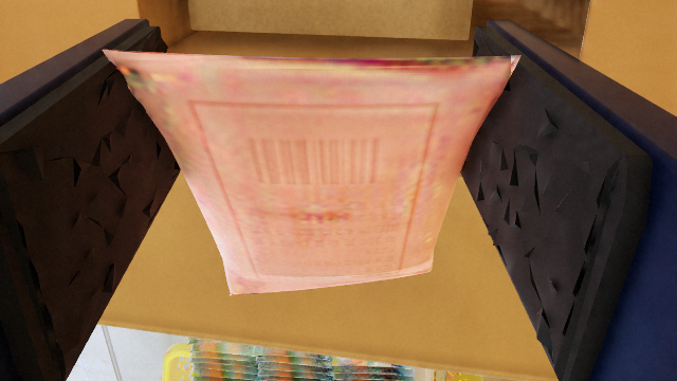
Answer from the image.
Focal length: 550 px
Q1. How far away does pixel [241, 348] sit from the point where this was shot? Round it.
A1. 61 cm

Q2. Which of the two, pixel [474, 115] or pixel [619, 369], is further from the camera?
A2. pixel [474, 115]

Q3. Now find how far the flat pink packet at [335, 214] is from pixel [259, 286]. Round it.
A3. 5 cm

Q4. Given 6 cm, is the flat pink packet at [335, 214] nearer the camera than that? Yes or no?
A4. no

